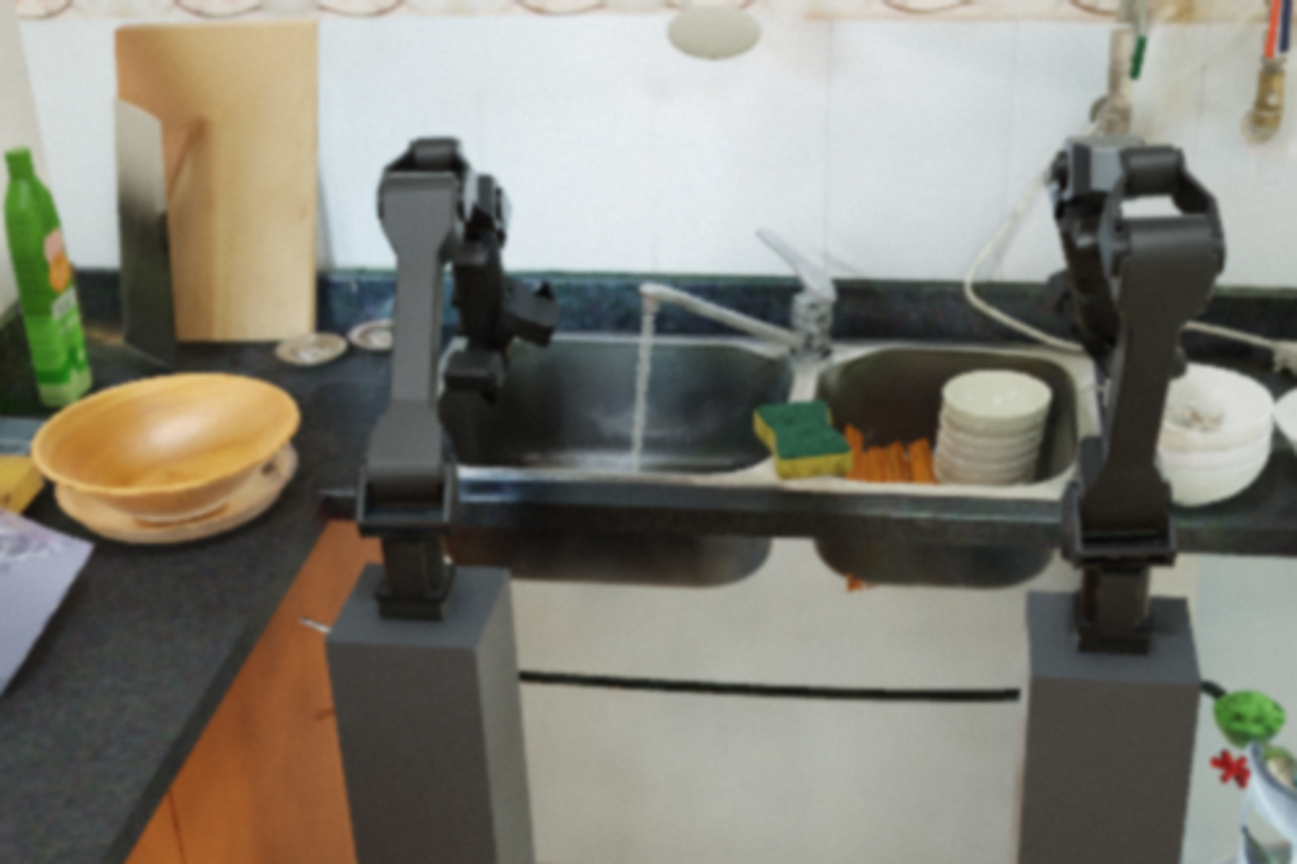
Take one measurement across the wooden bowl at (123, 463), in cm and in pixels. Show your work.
Physical size: about 24.7 cm
Edge pixels: (36, 469), (294, 433)
Size in pixels = sqrt((294 - 36)^2 + (469 - 433)^2) = 260 px
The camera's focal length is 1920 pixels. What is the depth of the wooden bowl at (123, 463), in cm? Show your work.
Depth = focal length * physical size / size in pixels = 1920 * 24.7 / 260 = 182.4 cm
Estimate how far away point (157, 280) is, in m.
2.224
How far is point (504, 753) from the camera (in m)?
1.832
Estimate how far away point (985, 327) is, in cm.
222.4
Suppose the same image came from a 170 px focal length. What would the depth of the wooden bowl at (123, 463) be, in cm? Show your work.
Depth = focal length * physical size / size in pixels = 170 * 24.7 / 260 = 16.1 cm
